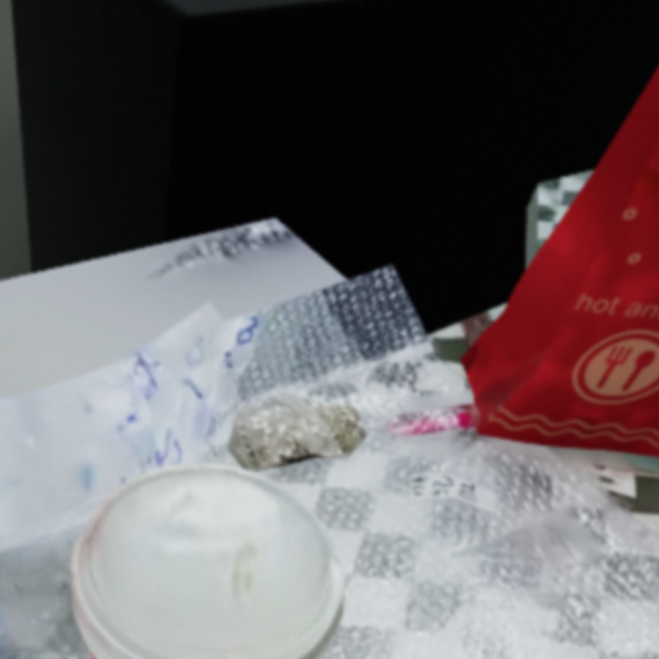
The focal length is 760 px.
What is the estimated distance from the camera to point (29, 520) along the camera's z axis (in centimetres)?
33.1

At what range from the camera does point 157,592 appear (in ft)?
0.707

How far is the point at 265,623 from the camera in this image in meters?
0.216

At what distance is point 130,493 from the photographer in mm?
243

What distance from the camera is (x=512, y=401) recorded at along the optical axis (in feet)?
1.622

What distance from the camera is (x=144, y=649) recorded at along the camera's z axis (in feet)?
0.648

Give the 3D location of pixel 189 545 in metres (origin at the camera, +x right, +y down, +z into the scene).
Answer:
(-0.044, 0.069, 0.232)

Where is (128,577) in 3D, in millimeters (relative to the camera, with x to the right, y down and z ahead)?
(-61, 76, 217)

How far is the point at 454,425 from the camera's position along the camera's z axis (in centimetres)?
49.5

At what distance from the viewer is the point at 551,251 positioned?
1.638 ft

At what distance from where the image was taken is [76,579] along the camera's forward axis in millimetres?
218
